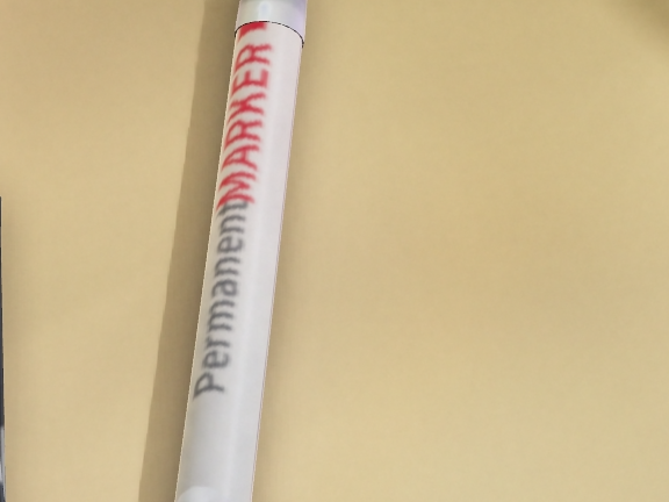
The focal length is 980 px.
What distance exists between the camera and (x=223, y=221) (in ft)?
0.686

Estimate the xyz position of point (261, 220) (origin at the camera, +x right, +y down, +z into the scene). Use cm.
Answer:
(-1.5, -0.7, 20.9)

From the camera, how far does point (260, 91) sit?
0.217 meters

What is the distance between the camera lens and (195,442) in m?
0.194

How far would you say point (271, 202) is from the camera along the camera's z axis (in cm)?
21.1

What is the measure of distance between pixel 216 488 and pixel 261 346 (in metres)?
0.030

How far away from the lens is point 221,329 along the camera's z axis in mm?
201

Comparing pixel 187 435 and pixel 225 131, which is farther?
pixel 225 131

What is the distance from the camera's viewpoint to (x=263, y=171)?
0.695ft

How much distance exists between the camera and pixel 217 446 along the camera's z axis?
0.193 meters

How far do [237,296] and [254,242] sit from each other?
0.012 meters

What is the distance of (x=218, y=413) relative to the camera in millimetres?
195

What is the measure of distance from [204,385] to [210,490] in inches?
0.82

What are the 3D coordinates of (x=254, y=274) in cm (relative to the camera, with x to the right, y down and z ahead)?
(-1.7, 0.5, 20.5)

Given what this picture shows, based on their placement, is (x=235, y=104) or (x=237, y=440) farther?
(x=235, y=104)

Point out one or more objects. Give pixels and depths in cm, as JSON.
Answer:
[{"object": "white marker", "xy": [266, 57], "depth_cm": 22.0}]

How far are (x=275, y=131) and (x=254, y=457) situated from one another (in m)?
0.070
